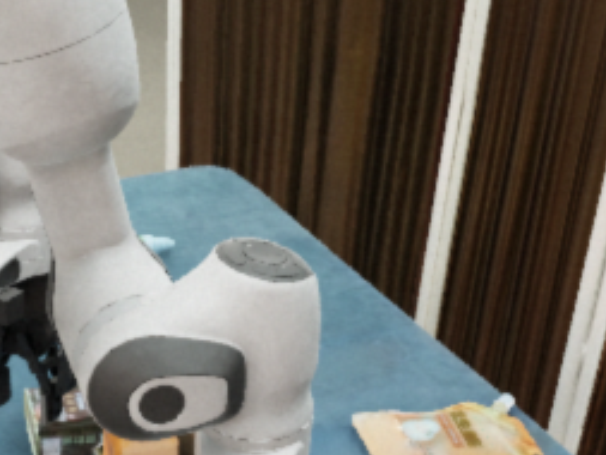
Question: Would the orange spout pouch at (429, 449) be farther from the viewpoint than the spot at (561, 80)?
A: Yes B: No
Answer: B: No

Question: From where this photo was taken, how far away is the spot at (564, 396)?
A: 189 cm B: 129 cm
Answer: A: 189 cm

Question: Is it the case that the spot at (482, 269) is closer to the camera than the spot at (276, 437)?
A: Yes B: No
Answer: B: No

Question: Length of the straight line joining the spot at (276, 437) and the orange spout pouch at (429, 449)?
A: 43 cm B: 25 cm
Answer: A: 43 cm

